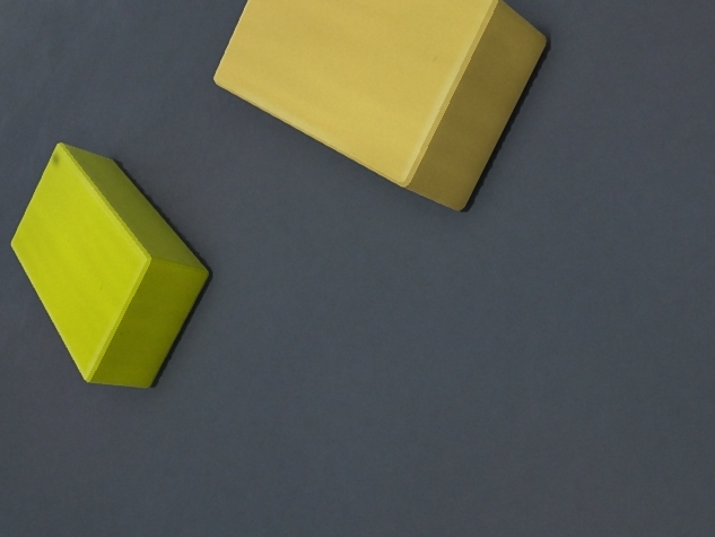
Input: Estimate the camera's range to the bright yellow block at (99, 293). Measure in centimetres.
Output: 16.6
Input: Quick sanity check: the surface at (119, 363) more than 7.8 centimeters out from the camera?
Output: Yes.
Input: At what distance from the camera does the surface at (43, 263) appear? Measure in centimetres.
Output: 18.7
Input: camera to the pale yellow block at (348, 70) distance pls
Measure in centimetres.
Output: 12.4
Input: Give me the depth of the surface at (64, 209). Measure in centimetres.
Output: 18.6
